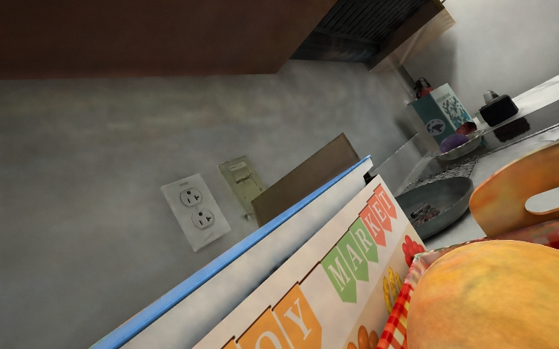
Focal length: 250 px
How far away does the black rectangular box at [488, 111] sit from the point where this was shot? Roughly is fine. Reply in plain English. In this image, the depth of the black rectangular box at [488, 111] is roughly 92 cm.
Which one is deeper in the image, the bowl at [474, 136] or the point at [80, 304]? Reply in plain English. Given the point at [80, 304] and the bowl at [474, 136], the farther one from the lens is the bowl at [474, 136].
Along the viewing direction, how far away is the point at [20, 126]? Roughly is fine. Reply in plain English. The point at [20, 126] is at a depth of 31 cm.
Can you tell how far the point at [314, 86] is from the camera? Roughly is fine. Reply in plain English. The point at [314, 86] sits 84 cm from the camera.
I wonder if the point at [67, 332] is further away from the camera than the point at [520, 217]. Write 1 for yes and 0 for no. 1
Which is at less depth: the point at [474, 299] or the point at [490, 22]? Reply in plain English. Comparing the point at [474, 299] with the point at [490, 22], the nearer to the camera is the point at [474, 299].
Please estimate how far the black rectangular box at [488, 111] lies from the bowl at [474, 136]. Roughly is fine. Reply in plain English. The distance separating the black rectangular box at [488, 111] and the bowl at [474, 136] is roughly 21 cm.
